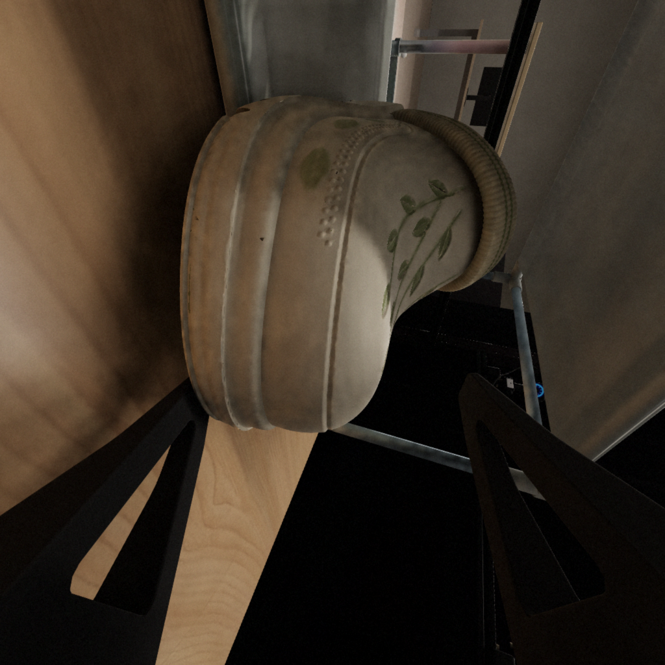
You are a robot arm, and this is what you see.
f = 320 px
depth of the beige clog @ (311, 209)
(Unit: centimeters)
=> 8.7
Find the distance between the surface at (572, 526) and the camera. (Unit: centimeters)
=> 6.3
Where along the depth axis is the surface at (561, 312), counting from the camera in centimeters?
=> 24.5
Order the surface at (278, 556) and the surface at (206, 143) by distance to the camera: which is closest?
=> surface at (206, 143)
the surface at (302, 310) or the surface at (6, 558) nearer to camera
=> surface at (6, 558)
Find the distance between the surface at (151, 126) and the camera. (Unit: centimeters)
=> 9.2
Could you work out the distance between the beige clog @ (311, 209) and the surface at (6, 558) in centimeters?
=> 9.1
